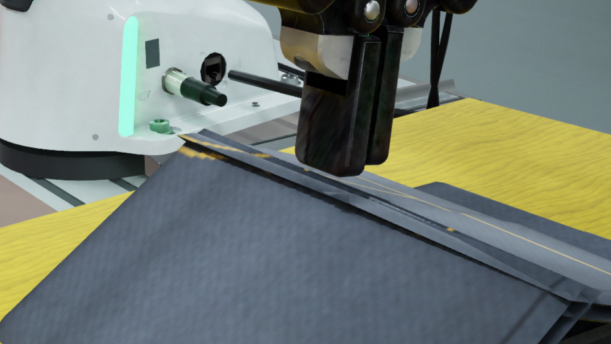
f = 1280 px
Prompt: Is the spot at pixel x=22, y=20 more than 100 cm from where the picture was taken?
Response: no

Prompt: Measure how far the spot at pixel x=583, y=222 and the spot at pixel x=497, y=178 are from each other. Measure in centimetres.
Response: The estimated distance from the spot at pixel x=497, y=178 to the spot at pixel x=583, y=222 is 5.7 cm.

Prompt: What is the distance between the camera and the spot at pixel x=46, y=277? Measure in centimetres.
Response: In this image, the depth of the spot at pixel x=46, y=277 is roughly 38.3 cm.

Prompt: please estimate depth for the spot at pixel x=137, y=292
Measure in centimetres.
Response: The spot at pixel x=137, y=292 appears at a camera distance of 36.0 cm.

Prompt: Quick one: the spot at pixel x=410, y=200 or the spot at pixel x=291, y=101, which is farther out from the camera?
Response: Comparing how far the spot at pixel x=291, y=101 and the spot at pixel x=410, y=200 are from the camera, the farther is the spot at pixel x=291, y=101.

